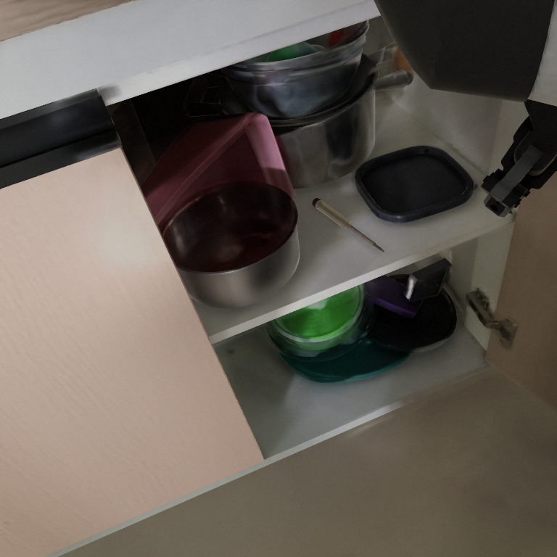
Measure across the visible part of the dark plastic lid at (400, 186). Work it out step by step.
Real span ≈ 13.9 cm
Opposite edges: (363, 199), (462, 166)
Apparent span = sqrt((462 - 363)^2 + (199 - 166)^2) = 104 px
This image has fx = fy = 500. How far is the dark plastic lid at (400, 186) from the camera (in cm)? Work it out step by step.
Depth = focal length * real span / apparent span = 500 * 13.9 / 104 = 66.8 cm
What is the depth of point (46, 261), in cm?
40.1
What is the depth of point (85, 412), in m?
0.541
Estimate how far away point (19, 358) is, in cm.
45.8
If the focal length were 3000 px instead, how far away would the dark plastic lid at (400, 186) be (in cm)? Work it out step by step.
Depth = focal length * real span / apparent span = 3000 * 13.9 / 104 = 401.0 cm
